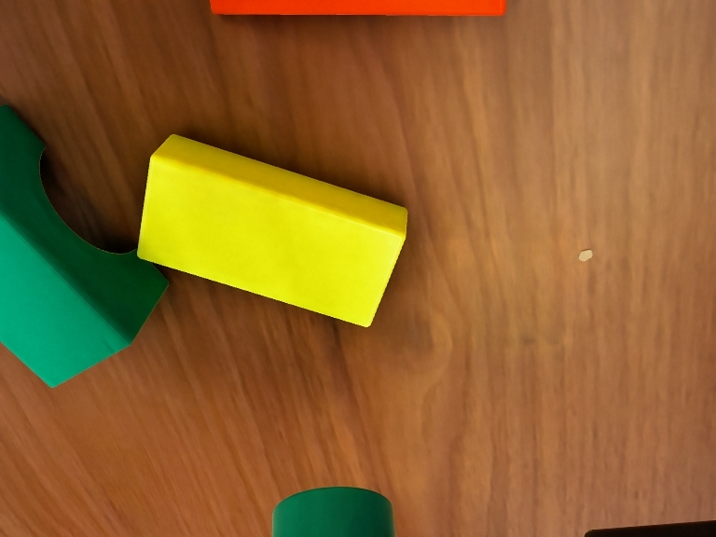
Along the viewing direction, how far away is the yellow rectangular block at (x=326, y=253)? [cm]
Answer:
15.6 cm
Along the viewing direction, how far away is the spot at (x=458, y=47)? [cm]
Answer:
14.3 cm
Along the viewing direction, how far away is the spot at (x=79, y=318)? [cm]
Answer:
15.5 cm
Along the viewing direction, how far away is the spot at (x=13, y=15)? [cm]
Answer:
14.9 cm
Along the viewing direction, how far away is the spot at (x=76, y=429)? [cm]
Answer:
21.8 cm
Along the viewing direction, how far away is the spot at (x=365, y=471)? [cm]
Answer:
21.6 cm
